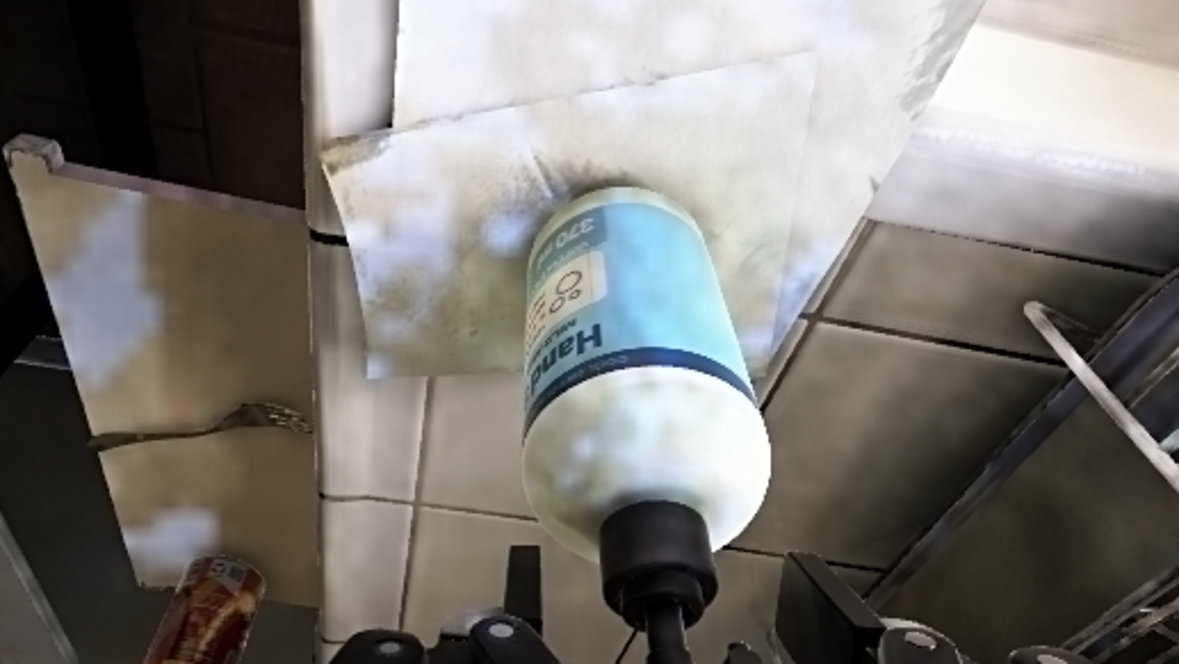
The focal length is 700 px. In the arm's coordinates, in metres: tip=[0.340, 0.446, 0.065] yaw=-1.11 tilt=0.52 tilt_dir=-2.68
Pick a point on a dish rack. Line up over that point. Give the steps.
Dish rack: at (999, 587)
Spot straight below the gripper: (614, 271)
Error right in the image ≈ 0.148 m
Error up in the image ≈ -0.082 m
Image right, in the arm's axes = (cos(yaw), sin(yaw)) = (cos(-1.11), sin(-1.11)) = (0.445, -0.896)
Image up, in the arm's axes = (-sin(yaw), cos(yaw)) = (0.896, 0.445)
Move = error right × image right + error up × image up = 0.148 × (0.445, -0.896) + (-0.082) × (0.896, 0.445) = (-0.008, -0.169) m
Target = tip + move = (0.340, 0.446) + (-0.008, -0.169) = (0.332, 0.277) m
Length of the move = √((-0.008)² + (-0.169)²) = 0.169 m
Already lined up (within 0.02 m)? 0.169 ≥ 0.02, so no
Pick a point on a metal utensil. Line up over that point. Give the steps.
Metal utensil: at (254, 414)
Spot straight below the gripper: (614, 271)
Error right in the image ≈ -0.216 m
Error up in the image ≈ -0.177 m
Image right, in the arm's axes = (cos(yaw), sin(yaw)) = (cos(-1.11), sin(-1.11)) = (0.445, -0.896)
Image up, in the arm's axes = (-sin(yaw), cos(yaw)) = (0.896, 0.445)
Move = error right × image right + error up × image up = -0.216 × (0.445, -0.896) + (-0.177) × (0.896, 0.445) = (-0.255, 0.115) m
Target = tip + move = (0.340, 0.446) + (-0.255, 0.115) = (0.085, 0.561) m
Length of the move = √((-0.255)² + 0.115²) = 0.280 m
Already lined up (within 0.02 m)? 0.280 ≥ 0.02, so no
